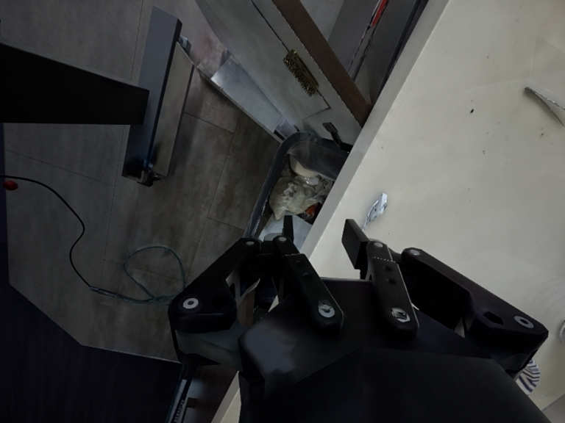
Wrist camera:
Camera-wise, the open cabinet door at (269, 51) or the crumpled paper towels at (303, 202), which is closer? Between the open cabinet door at (269, 51) and the crumpled paper towels at (303, 202), the one closer to the camera is the open cabinet door.
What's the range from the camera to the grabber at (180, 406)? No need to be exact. The distance from the camera to the grabber at (180, 406) is 35 inches.
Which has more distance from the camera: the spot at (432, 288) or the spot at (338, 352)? Of the spot at (338, 352) and the spot at (432, 288), the one farther from the camera is the spot at (432, 288).
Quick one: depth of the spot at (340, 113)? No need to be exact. From the viewpoint of this photo, the spot at (340, 113) is 10 inches away.
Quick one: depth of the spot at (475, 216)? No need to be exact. Along the camera's viewing axis, the spot at (475, 216) is 10 inches out.
